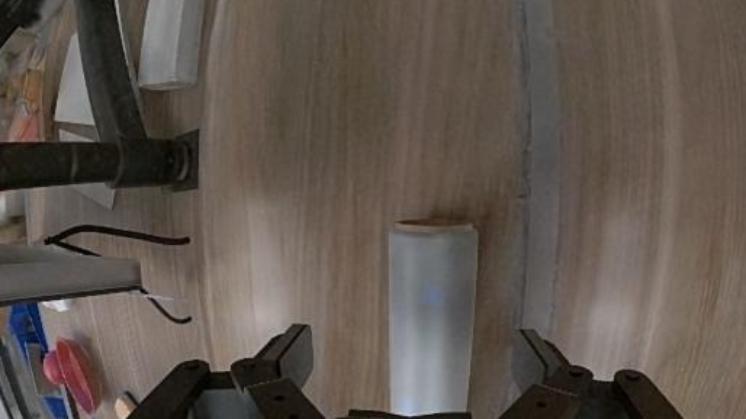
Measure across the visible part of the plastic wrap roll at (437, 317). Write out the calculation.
Physical size ~ 4.5 cm
Edges: (388, 317), (474, 317)
Size in the image = 474 - 388 = 86 px
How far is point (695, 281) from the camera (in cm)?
17.2
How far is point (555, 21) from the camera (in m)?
0.17
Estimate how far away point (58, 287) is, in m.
0.16
